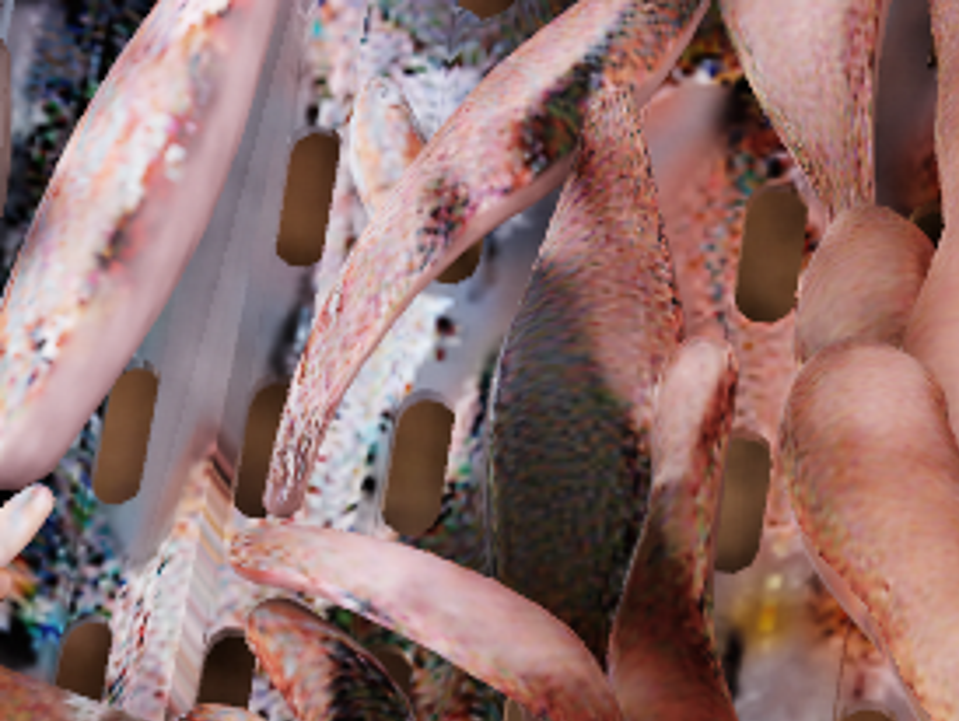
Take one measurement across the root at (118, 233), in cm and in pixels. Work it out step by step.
Real span: about 2.3 cm
Endpoints: (42, 196), (185, 267)
Apparent span = sqrt((185 - 42)^2 + (267 - 196)^2) = 160 px
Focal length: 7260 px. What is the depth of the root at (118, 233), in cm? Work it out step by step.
Depth = focal length * real span / apparent span = 7260 * 2.3 / 160 = 104.4 cm
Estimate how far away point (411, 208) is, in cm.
103.0
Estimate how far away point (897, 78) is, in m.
1.070
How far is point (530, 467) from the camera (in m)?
1.009
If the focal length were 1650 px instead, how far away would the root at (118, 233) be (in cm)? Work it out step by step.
Depth = focal length * real span / apparent span = 1650 * 2.3 / 160 = 23.7 cm
